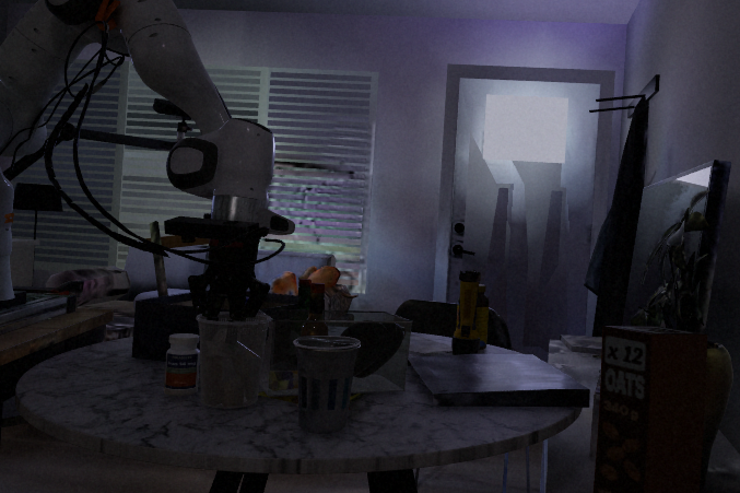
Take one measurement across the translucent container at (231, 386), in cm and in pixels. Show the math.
Real size ≈ 9.5 cm
Opposite edges: (200, 360), (263, 360)
Size in the image = 263 − 200 = 63 px
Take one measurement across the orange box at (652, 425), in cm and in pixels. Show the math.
Real size ≈ 16.9 cm
Opposite edges: (597, 422), (703, 429)
Size in the image = √((703 − 597)² + (429 − 422)²) = 106 px
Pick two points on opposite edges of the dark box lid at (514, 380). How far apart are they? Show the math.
Real size ≈ 28.6 cm
Opposite edges: (422, 379), (575, 381)
Size in the image = √((575 − 422)² + (381 − 379)²) = 153 px
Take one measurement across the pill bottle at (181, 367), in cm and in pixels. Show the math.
Real size ≈ 8.3 cm
Opposite edges: (181, 344), (181, 395)
Size in the image = 395 − 344 = 51 px
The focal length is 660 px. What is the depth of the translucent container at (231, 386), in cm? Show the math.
Distance from the camera = focal length × real size / size in the image = 660 × 9.5 / 63 = 99.5 cm
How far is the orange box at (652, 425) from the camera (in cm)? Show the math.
Distance from the camera = focal length × real size / size in the image = 660 × 16.9 / 106 = 105.2 cm
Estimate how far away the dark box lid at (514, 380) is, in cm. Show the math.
Distance from the camera = focal length × real size / size in the image = 660 × 28.6 / 153 = 123.4 cm
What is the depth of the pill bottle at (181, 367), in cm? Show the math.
Distance from the camera = focal length × real size / size in the image = 660 × 8.3 / 51 = 107.4 cm
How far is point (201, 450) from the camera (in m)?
0.847
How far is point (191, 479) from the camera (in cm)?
257.7
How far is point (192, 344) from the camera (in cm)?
109.7
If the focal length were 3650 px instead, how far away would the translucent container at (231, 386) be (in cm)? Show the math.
Distance from the camera = focal length × real size / size in the image = 3650 × 9.5 / 63 = 550.4 cm
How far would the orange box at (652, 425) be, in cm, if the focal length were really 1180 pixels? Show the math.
Distance from the camera = focal length × real size / size in the image = 1180 × 16.9 / 106 = 188.1 cm
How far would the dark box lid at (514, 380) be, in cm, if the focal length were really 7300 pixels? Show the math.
Distance from the camera = focal length × real size / size in the image = 7300 × 28.6 / 153 = 1364.6 cm
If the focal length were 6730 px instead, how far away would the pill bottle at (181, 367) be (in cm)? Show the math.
Distance from the camera = focal length × real size / size in the image = 6730 × 8.3 / 51 = 1095.3 cm
